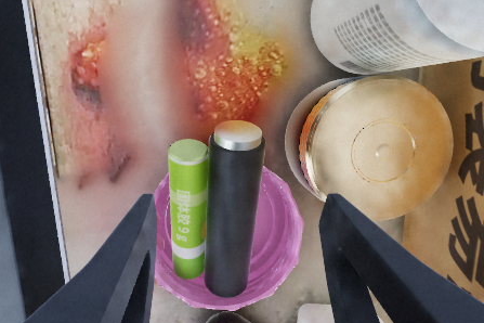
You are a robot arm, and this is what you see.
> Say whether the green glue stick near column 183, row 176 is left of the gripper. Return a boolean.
true
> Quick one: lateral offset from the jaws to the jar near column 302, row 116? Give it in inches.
I'd say 1.1 in to the right.
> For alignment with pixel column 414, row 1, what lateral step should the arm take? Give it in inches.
1.6 in to the right, roughly.
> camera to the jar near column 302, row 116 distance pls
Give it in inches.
Roughly 5.7 in from the viewpoint.
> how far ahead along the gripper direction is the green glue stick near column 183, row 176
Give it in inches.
I'd say 1.0 in.
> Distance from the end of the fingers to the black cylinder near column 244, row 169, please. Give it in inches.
I estimate 0.9 in.
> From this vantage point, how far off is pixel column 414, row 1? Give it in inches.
I'd say 3.5 in.
